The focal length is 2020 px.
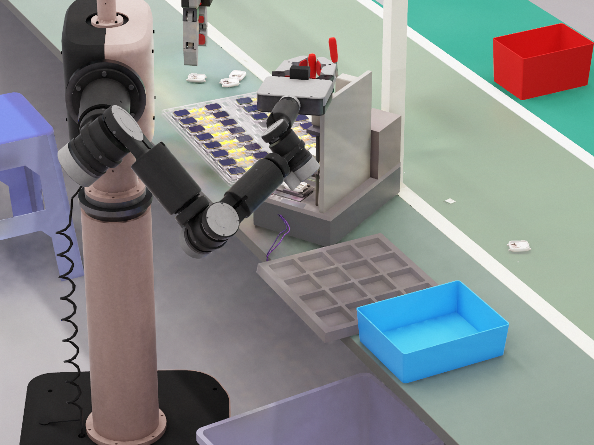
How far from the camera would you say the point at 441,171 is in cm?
484.9

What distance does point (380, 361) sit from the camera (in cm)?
411.0

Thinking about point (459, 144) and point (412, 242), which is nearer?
point (412, 242)

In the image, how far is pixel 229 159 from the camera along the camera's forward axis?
486.8 cm

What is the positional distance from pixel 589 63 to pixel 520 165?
1.672 feet

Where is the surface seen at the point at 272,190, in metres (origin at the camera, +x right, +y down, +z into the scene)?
(-0.048, -0.063, 3.981)

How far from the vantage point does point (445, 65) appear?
538.6 cm

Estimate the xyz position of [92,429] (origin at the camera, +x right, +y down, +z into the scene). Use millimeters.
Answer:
(-482, 488, 4755)

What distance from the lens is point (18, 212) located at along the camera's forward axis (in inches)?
241.94

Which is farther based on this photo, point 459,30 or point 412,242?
point 459,30

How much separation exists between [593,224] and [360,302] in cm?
66.4

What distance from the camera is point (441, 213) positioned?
466.4 centimetres

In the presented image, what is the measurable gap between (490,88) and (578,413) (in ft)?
4.905

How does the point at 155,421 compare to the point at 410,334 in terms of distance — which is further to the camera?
the point at 155,421

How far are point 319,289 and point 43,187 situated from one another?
1623 millimetres

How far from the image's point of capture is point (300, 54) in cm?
544.7

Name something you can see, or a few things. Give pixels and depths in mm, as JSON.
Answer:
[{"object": "clear plastic tray", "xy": [248, 121], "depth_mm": 5053}, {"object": "blue bin", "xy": [457, 321], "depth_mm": 4242}, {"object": "white rail", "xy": [561, 321], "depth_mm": 4245}]

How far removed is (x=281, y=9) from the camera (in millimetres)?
5717
